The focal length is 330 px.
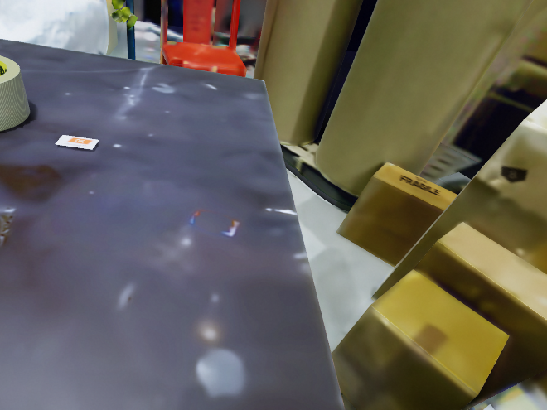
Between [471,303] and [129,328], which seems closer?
[129,328]

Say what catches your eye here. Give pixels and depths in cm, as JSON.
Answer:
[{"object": "red seat", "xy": [213, 58], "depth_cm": 183.4}]

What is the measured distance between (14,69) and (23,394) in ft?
1.11

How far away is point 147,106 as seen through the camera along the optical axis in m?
0.44

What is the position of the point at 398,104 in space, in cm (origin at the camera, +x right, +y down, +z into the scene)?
(43.4, -35.9, 142.5)

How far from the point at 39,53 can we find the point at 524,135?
3.385 ft

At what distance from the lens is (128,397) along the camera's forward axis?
166 mm

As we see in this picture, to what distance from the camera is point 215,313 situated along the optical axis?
22.6cm

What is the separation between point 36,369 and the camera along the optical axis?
16.0cm

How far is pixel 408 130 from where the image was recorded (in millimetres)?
1470

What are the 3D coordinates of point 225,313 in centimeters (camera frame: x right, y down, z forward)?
(-3.7, 7.9, 22.8)

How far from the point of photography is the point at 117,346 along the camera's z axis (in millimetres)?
185

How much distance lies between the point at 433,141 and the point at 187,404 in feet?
5.12

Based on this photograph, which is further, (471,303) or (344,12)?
(344,12)

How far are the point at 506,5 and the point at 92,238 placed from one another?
1.46 m

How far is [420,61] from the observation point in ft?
4.40

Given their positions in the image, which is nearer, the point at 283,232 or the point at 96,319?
the point at 96,319

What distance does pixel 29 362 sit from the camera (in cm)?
16.1
